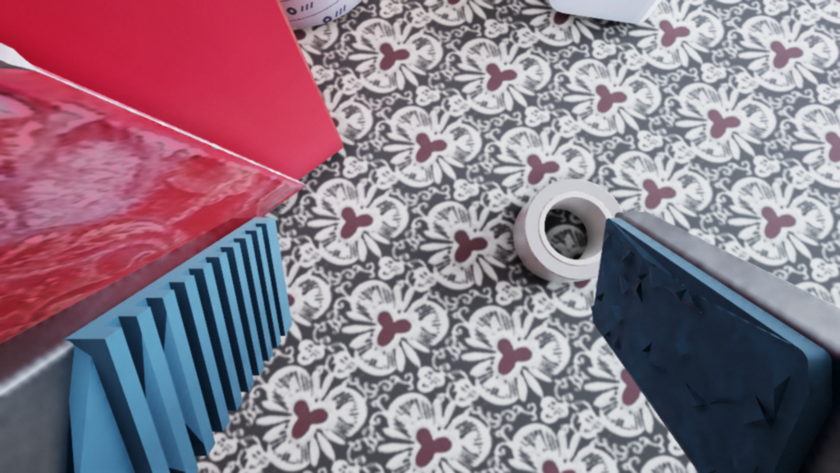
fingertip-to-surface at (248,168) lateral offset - left by 6 cm
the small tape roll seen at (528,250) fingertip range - 8 cm
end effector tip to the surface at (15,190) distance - 9 cm
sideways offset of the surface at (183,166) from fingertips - left by 7 cm
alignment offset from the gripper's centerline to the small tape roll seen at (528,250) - right by 4 cm, then down by 2 cm
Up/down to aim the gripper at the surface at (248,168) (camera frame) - up
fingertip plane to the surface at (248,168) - 6 cm
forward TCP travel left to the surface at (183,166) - 4 cm
